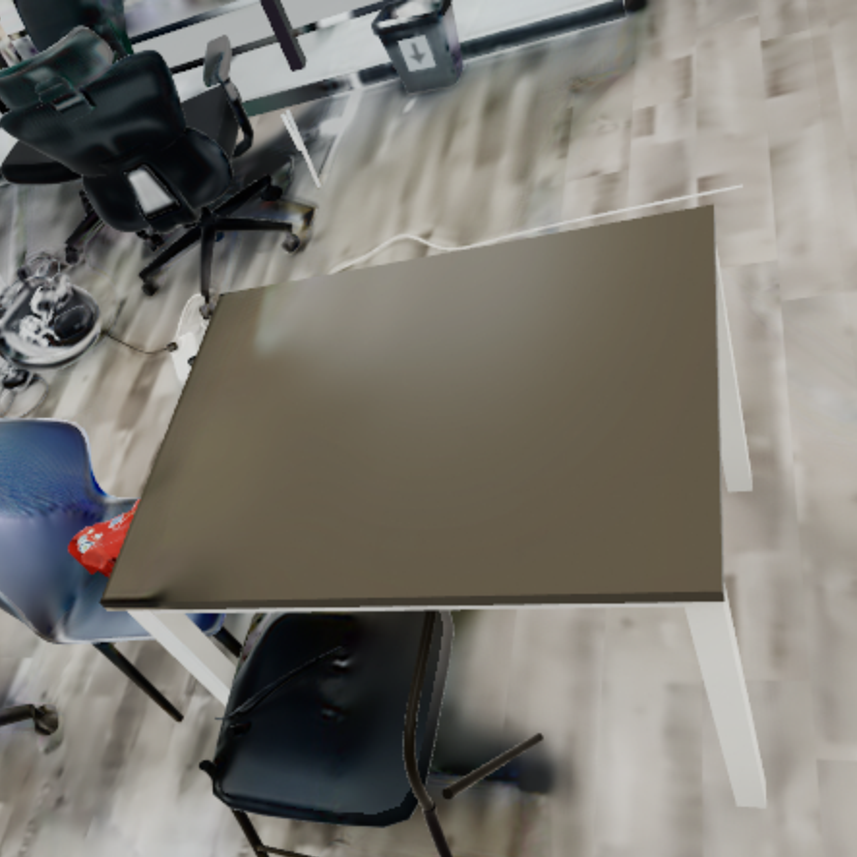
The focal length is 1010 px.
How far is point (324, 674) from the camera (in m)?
1.91
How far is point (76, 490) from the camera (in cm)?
239.3
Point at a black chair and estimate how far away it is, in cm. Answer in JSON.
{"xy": [360, 676], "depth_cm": 187.2}
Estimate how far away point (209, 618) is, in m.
2.10
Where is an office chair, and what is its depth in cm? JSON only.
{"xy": [78, 78], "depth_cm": 276.6}
